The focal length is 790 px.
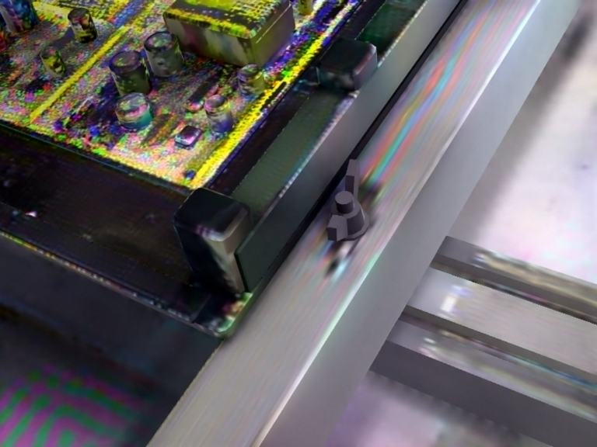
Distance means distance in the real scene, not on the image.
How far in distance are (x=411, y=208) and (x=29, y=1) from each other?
0.527 ft

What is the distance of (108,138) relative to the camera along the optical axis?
0.240 metres

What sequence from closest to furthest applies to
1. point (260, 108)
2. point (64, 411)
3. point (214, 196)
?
1. point (214, 196)
2. point (260, 108)
3. point (64, 411)

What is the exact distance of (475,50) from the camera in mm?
253

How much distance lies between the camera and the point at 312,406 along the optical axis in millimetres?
199

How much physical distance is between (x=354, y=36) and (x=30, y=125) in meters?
0.108

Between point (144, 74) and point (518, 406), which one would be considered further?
point (144, 74)

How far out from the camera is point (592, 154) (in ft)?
0.998

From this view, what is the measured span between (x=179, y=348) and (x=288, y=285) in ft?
0.277

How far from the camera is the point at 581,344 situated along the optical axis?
226mm

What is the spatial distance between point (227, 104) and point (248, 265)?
0.198ft

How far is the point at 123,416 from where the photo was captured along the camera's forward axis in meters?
0.259

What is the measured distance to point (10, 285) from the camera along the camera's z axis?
30.2 centimetres

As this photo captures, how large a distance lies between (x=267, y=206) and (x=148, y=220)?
1.65 inches

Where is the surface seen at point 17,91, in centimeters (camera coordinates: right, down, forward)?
(-9.4, -4.4, 26.2)

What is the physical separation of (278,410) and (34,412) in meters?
0.120

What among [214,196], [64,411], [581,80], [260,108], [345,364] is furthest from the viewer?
[581,80]

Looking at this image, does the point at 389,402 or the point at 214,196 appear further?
the point at 389,402

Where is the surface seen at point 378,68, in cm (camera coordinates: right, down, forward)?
(2.2, -4.4, 22.1)

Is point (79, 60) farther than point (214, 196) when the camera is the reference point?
Yes

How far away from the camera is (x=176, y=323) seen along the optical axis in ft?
0.919

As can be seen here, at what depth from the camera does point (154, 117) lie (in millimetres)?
244

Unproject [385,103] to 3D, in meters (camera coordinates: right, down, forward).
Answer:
(0.026, -0.036, 0.235)
